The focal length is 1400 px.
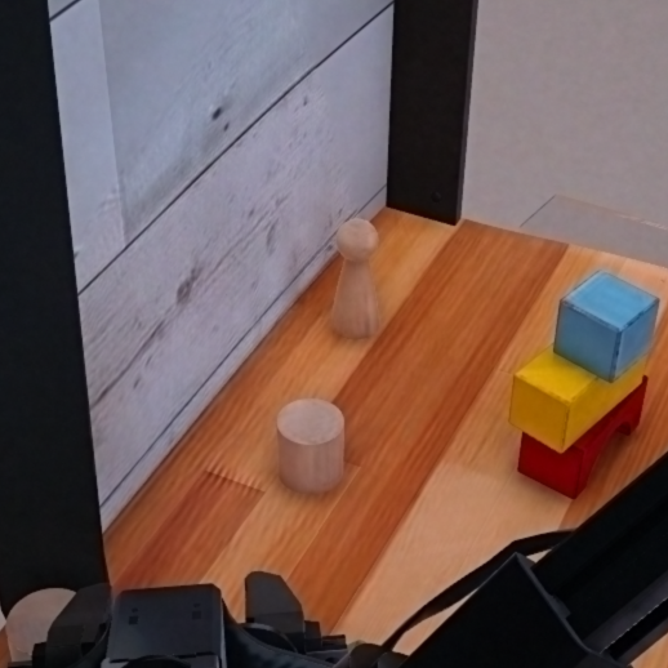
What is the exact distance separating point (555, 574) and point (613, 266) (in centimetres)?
48.8

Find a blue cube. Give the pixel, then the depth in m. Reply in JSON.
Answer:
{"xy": [597, 314], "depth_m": 0.557}

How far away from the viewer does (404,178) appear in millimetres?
753

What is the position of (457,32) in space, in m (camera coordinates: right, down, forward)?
(0.060, -0.148, 0.686)

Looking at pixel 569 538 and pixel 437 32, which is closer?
pixel 569 538

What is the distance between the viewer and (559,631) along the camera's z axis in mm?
250

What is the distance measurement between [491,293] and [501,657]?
1.525 feet

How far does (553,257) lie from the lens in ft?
2.411

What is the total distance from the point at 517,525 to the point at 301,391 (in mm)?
125

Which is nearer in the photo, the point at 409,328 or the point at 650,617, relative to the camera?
the point at 650,617

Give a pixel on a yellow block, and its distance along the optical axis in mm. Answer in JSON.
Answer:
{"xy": [570, 392], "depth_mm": 564}

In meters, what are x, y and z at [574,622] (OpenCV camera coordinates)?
(0.044, 0.052, 0.253)

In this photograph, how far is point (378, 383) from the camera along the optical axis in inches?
25.82

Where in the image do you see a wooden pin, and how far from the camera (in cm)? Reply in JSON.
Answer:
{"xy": [348, 301], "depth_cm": 67.0}

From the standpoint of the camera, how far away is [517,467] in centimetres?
60.9

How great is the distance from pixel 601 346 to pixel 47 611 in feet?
0.782

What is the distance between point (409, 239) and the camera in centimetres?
74.6

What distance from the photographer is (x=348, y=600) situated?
55.5 centimetres

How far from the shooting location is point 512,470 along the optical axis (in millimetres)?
612

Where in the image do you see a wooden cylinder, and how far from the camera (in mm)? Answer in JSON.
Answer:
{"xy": [298, 457], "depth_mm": 586}

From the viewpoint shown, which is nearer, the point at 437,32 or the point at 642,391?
the point at 642,391

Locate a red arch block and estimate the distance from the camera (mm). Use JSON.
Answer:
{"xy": [584, 454], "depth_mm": 582}
